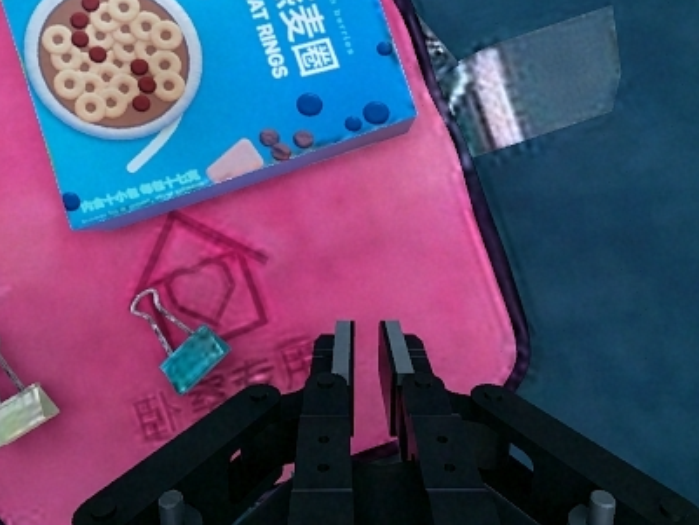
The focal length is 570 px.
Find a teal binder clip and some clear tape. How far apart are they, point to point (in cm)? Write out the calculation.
Teal binder clip: pixel (201, 356), depth ≈ 28.3 cm
Clear tape: pixel (494, 110), depth ≈ 29.8 cm
Gap in the image plane ≈ 19.6 cm
Depth gap = 29.8 - 28.3 = 1.5 cm
Total distance = √(gap in the image plane² + depth gap²) = √(19.6² + 1.5²) = 19.7 cm
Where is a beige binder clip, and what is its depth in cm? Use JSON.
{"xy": [32, 400], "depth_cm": 28.6}
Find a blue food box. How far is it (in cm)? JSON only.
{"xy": [171, 88], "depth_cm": 25.6}
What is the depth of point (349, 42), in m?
0.26
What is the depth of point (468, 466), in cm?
12.0
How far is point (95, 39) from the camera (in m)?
0.26
